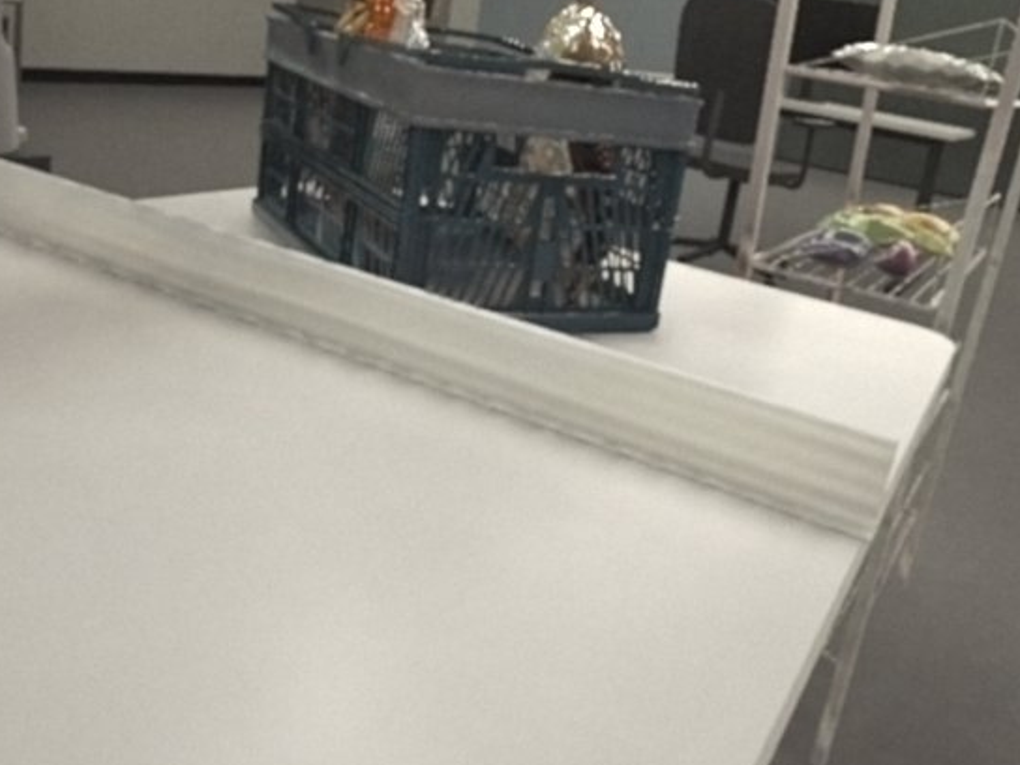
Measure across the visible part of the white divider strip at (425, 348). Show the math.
Real size ≈ 4.6 cm
Endpoints: (414, 382), (442, 298)
Size in pixels = √((442 - 414)² + (382 - 298)²) = 89 px
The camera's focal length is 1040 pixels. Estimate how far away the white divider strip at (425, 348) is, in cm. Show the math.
Depth = focal length × real size / size in pixels = 1040 × 4.6 / 89 = 53.8 cm
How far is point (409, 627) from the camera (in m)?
0.331
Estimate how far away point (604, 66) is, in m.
0.636
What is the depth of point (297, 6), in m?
0.797
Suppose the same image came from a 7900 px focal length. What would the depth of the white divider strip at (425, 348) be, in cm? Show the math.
Depth = focal length × real size / size in pixels = 7900 × 4.6 / 89 = 408.3 cm
